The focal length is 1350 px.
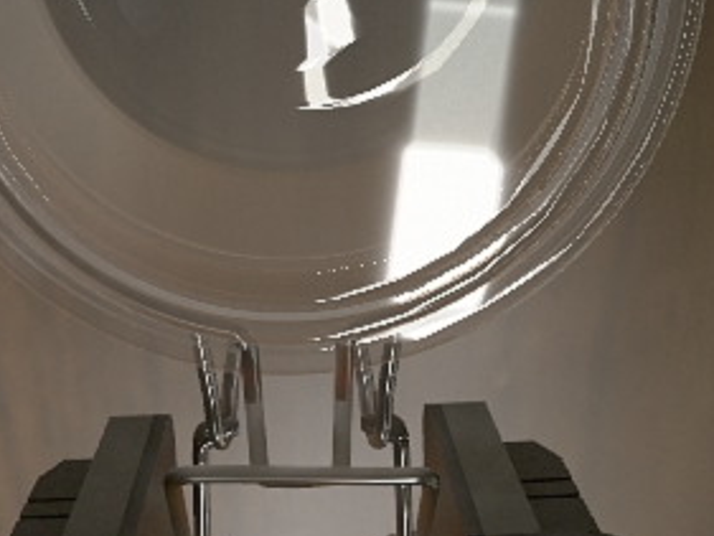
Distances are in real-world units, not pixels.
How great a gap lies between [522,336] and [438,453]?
3.58 inches

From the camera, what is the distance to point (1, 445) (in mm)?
227

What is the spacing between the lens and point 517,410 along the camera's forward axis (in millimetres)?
231

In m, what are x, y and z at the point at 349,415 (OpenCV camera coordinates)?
(-0.001, 0.016, 0.142)

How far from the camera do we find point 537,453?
0.146m

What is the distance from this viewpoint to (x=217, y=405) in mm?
153

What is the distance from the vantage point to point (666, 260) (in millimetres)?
226

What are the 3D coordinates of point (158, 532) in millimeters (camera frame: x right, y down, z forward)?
(-20, 27, 137)

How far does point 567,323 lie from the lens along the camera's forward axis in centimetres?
22.8

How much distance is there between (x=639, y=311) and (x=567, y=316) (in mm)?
12

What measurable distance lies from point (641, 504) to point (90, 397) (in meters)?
0.097

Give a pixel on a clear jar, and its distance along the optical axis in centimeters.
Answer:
(417, 151), 12.6 centimeters

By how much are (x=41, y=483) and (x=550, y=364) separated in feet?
0.360

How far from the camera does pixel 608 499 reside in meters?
0.236

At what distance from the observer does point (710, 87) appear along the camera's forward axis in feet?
0.719
